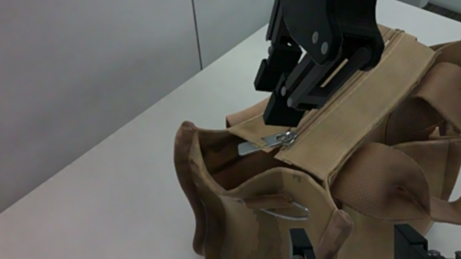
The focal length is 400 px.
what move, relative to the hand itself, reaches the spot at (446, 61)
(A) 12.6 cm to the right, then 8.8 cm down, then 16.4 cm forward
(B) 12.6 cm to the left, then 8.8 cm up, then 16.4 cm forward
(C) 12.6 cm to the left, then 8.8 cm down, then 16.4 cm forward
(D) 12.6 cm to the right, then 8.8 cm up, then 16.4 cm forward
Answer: (D) 12.6 cm to the right, then 8.8 cm up, then 16.4 cm forward
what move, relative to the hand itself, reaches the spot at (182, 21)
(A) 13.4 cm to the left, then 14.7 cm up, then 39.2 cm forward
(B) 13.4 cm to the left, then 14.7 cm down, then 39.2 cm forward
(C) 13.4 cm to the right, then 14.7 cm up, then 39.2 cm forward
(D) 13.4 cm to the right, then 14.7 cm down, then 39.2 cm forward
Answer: (A) 13.4 cm to the left, then 14.7 cm up, then 39.2 cm forward
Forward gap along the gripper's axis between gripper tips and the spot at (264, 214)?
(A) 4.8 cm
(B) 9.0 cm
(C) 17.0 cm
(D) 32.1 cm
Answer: (B) 9.0 cm
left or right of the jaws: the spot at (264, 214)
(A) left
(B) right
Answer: (A) left
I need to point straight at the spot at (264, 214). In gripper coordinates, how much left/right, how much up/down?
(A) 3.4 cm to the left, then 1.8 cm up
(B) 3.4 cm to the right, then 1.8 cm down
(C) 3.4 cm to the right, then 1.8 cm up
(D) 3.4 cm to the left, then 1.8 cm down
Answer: (D) 3.4 cm to the left, then 1.8 cm down
